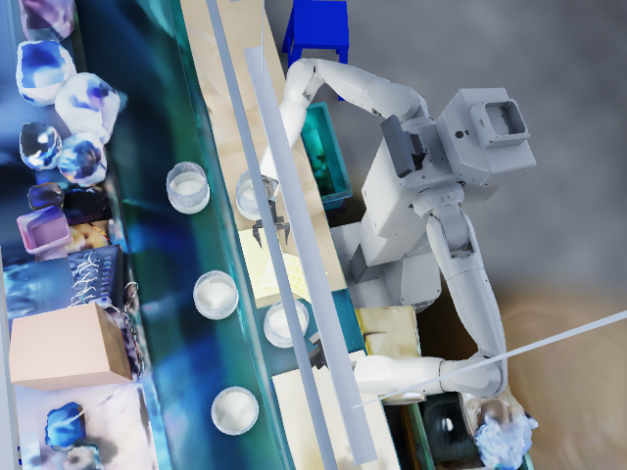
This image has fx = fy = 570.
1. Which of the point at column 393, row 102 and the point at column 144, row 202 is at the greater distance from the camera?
The point at column 144, row 202
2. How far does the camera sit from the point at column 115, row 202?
2.34 meters
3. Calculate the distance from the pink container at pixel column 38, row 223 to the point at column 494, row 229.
2.33 meters
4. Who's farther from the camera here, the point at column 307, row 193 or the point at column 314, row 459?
The point at column 307, row 193
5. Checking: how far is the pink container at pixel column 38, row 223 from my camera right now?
2.27 meters
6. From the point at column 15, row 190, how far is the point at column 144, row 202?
0.52 meters
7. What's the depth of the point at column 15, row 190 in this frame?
2.32 meters
